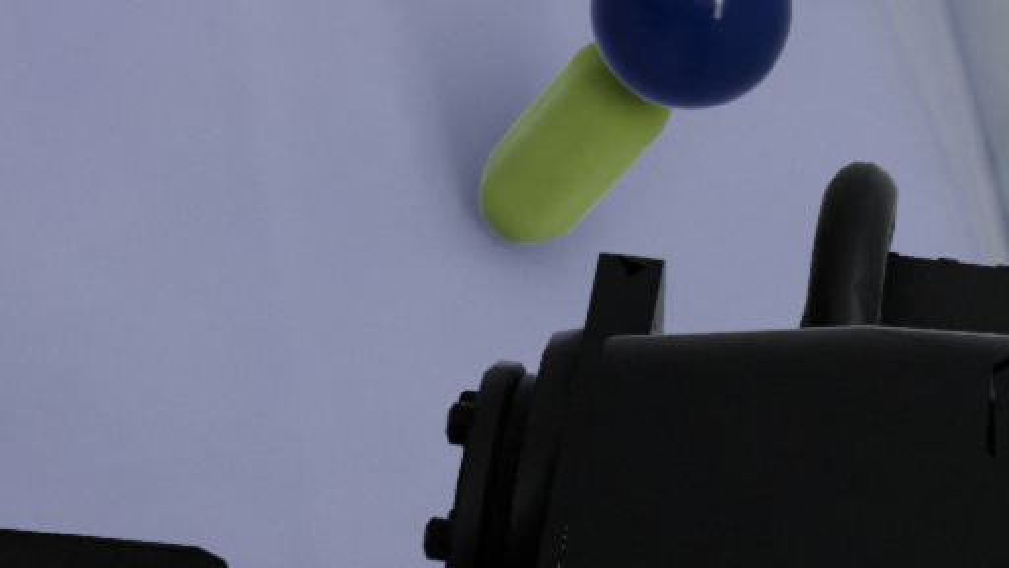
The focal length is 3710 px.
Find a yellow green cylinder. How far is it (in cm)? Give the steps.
Pixel: (558, 166)
Edge pixels: (521, 116), (606, 191)
Size in pixels = √((606 − 521)² + (191 − 116)²) = 113 px
True size ≈ 2.1 cm
Depth = focal length × true size / size in pixels = 3710 × 2.1 / 113 = 68.9 cm
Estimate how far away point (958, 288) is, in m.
0.333
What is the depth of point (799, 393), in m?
0.260
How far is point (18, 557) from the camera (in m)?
0.398
